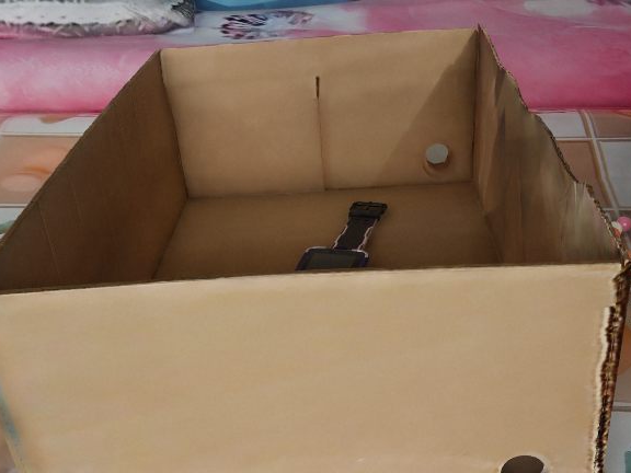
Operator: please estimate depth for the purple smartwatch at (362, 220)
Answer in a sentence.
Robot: The purple smartwatch at (362, 220) appears at a camera distance of 51.0 centimeters.
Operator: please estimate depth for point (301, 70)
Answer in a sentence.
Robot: Point (301, 70) appears at a camera distance of 52.0 centimeters.
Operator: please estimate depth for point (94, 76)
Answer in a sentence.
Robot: Point (94, 76) appears at a camera distance of 75.4 centimeters.
